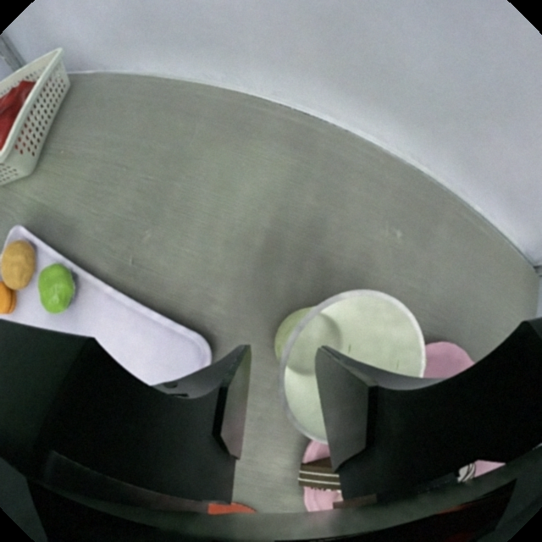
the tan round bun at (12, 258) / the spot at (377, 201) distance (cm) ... 42
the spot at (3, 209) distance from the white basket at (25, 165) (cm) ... 8
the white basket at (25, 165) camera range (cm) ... 19
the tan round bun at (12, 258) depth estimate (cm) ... 17
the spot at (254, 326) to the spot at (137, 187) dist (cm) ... 19
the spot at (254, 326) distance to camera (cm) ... 22
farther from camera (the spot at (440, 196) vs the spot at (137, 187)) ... spot at (440, 196)
